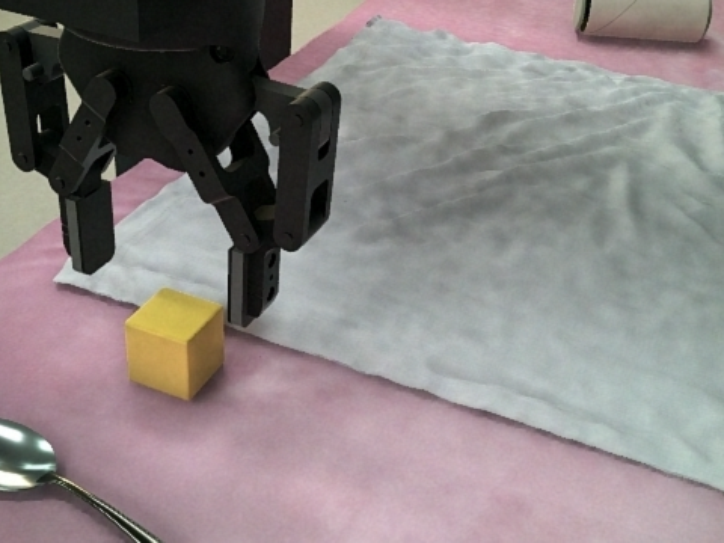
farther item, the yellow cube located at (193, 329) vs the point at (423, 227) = the point at (423, 227)
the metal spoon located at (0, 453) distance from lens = 38.7 cm
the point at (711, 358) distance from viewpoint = 47.1 cm
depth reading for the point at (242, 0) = 33.3 cm
